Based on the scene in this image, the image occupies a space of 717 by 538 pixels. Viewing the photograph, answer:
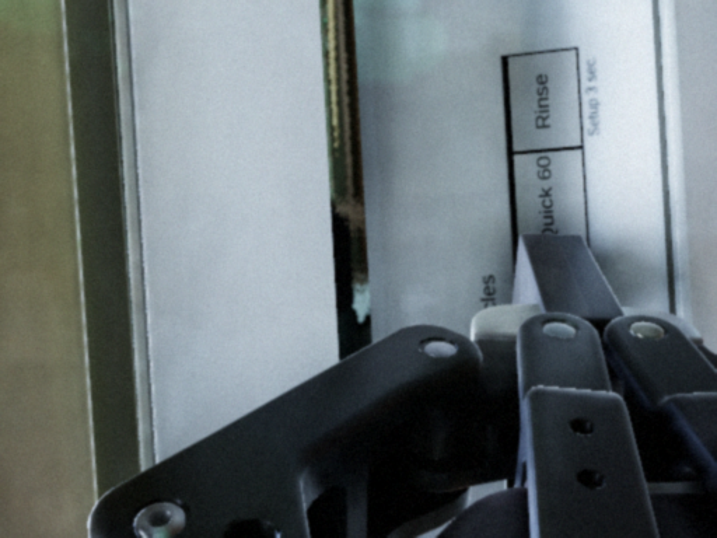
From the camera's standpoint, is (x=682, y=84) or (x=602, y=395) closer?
(x=602, y=395)

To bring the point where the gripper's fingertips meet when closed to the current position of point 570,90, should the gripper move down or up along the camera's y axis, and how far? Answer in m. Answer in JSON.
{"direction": "up", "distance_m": 0.038}

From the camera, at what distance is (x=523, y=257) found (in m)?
0.160

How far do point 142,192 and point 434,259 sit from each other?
63 mm

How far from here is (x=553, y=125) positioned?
0.173 m

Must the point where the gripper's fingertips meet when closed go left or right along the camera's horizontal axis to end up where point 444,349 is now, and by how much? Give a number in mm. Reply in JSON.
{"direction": "left", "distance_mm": 25}

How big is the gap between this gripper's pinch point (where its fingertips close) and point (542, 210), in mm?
15

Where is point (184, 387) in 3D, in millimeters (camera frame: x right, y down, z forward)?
(-30, 20, 146)

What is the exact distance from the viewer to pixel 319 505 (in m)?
0.110

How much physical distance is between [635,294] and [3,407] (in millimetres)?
125

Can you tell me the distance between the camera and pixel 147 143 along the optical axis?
145mm

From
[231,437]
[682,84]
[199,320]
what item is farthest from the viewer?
[682,84]

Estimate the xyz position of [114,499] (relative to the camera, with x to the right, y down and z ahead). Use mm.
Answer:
(-26, 24, 90)

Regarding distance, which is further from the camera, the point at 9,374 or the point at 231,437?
the point at 9,374

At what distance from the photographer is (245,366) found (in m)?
0.147

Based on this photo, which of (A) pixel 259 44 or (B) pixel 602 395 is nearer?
(B) pixel 602 395

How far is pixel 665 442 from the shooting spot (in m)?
0.104

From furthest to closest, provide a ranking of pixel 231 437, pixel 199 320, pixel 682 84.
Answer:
pixel 682 84 → pixel 199 320 → pixel 231 437

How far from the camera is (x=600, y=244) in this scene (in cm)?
17.1

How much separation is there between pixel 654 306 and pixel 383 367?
0.258 feet

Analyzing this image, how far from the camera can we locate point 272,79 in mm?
147

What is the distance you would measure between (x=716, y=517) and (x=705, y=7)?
0.113 metres

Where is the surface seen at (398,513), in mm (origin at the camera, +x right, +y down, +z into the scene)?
(6, 35, 121)

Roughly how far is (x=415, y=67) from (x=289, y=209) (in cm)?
5.0

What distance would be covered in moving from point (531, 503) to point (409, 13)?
0.119 m

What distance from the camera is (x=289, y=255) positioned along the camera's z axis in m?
0.148

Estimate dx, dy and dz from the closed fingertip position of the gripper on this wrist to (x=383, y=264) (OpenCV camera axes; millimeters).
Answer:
(-32, -3, 8)
